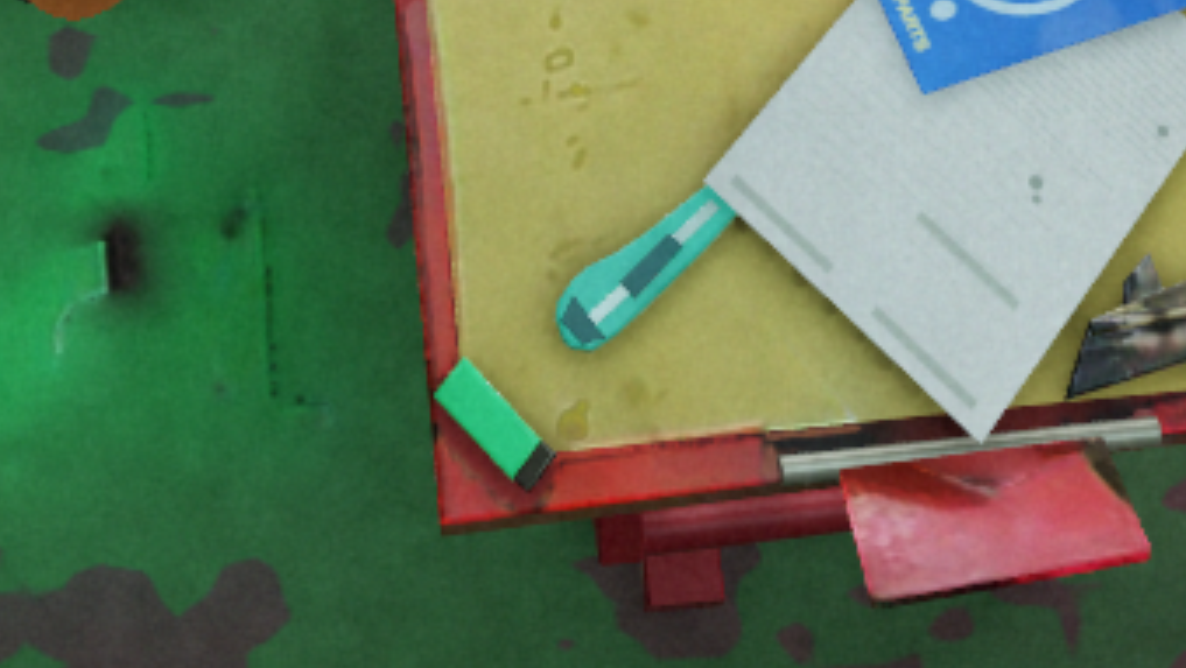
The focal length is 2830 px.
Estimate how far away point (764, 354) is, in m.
1.600
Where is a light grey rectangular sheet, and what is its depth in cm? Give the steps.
Position in the image: (844, 197)
Edges: (836, 24), (1112, 253)
Size in the image = √((1112 - 836)² + (253 - 24)²) = 359 px
Physical size ≈ 20.4 cm
Depth = focal length × physical size / size in the image = 2830 × 20.4 / 359 = 160.8 cm
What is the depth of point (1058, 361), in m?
1.598
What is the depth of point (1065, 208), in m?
1.610
